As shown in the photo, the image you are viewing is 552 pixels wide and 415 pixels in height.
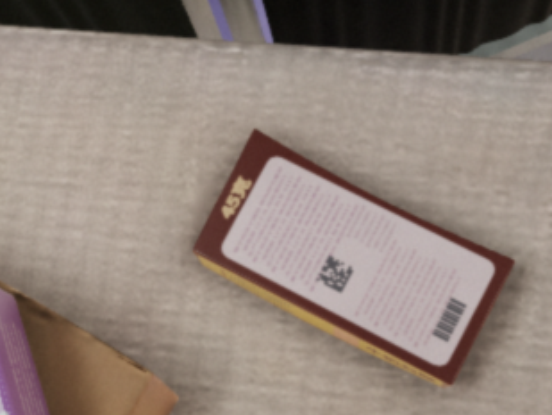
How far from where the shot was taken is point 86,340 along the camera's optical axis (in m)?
0.41

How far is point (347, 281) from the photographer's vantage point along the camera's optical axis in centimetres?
43.9

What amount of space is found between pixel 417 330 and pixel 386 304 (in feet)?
0.05

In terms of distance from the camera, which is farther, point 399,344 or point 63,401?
point 399,344

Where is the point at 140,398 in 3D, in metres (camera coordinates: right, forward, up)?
(-0.048, 0.402, -0.068)

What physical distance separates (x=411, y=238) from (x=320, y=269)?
0.04 meters

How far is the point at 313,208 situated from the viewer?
0.45m

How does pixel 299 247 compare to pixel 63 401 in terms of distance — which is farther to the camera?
pixel 299 247

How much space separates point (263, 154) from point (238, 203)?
0.02 m

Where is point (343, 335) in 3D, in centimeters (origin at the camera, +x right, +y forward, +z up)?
(2.7, 44.5, -5.0)

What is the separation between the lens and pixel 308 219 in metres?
0.45

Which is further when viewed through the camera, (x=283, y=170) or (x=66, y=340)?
(x=283, y=170)

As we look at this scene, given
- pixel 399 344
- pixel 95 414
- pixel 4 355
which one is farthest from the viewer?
pixel 399 344

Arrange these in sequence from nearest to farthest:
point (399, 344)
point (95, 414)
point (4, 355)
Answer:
point (4, 355) < point (95, 414) < point (399, 344)

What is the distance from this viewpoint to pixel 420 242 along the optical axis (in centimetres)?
44.1

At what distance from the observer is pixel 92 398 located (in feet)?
1.32

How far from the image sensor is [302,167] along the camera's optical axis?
45.2 centimetres

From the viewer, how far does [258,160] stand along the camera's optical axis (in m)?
0.45

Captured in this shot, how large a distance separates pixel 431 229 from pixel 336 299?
0.04 meters

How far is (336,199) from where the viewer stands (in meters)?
0.45

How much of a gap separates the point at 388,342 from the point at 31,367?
13.4cm

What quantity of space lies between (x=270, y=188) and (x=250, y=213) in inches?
0.50

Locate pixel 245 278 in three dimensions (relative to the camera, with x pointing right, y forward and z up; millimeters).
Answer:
(-12, 443, -27)
